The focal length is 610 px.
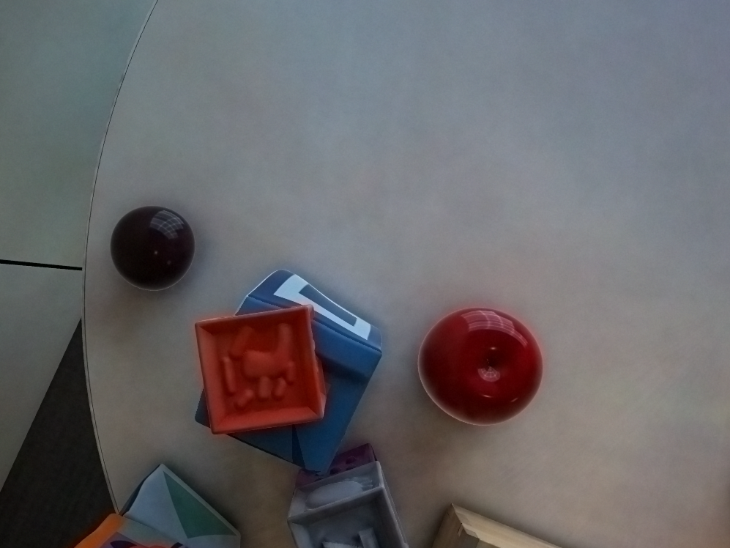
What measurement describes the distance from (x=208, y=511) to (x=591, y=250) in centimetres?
31.5

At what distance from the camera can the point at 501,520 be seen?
0.418 meters

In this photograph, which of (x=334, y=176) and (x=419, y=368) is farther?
(x=334, y=176)

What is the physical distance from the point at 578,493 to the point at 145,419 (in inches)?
12.01

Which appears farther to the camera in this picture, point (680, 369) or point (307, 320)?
point (680, 369)

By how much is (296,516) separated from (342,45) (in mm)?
307

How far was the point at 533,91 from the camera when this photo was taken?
1.410ft

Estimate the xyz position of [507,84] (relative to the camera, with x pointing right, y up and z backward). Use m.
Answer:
(0.098, 0.130, -0.429)

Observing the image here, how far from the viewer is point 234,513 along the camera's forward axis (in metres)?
0.410

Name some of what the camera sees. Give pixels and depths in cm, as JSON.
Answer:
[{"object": "red block", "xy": [245, 387], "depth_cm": 28.3}, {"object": "gray block", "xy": [321, 516], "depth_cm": 30.8}, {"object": "red apple", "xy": [474, 355], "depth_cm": 35.0}, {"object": "dark round fruit", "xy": [152, 264], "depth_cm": 36.6}]

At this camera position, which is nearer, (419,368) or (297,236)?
(419,368)

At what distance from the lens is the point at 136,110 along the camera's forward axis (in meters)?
0.418

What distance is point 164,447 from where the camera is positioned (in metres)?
0.410

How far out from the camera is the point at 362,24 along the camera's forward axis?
426 mm

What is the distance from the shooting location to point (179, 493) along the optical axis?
38.4 centimetres

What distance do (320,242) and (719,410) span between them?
0.985 feet

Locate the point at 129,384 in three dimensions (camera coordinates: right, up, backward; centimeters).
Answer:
(-16.4, -7.7, -41.1)

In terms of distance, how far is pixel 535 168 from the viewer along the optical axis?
1.404 feet
